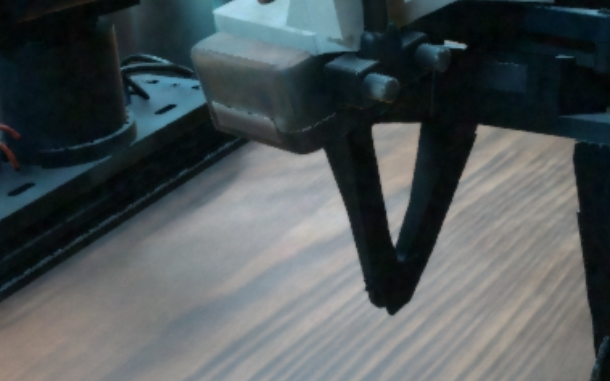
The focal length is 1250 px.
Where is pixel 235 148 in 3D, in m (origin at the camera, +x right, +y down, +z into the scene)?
(-0.039, -0.024, 0.705)

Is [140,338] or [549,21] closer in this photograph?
[549,21]

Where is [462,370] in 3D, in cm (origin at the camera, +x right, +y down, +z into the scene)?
(6.0, 6.9, 48.0)

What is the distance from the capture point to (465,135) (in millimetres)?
408

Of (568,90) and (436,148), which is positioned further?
(436,148)

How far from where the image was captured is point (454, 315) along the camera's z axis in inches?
20.38

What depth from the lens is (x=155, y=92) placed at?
2.260 ft

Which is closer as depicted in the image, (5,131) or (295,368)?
(295,368)

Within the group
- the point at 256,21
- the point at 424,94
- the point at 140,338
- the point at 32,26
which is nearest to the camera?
the point at 256,21

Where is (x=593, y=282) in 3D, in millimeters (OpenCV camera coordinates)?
(74, 23, 321)

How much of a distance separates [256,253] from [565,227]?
0.144m

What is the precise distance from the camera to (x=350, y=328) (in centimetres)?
51.6

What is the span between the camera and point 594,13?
0.303m

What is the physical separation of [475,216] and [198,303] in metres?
0.144

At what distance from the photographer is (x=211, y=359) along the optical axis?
0.503 m

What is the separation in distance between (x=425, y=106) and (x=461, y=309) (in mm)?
152

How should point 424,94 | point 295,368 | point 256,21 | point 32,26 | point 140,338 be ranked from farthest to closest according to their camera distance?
point 32,26 > point 140,338 > point 295,368 > point 424,94 > point 256,21

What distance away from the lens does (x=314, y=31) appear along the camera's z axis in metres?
0.286

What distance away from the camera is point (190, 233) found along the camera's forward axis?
0.612 metres

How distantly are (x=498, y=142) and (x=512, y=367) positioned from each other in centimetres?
22.8

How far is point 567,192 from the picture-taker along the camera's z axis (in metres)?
0.618

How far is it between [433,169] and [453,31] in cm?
7.5

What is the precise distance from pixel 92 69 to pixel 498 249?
0.207 metres
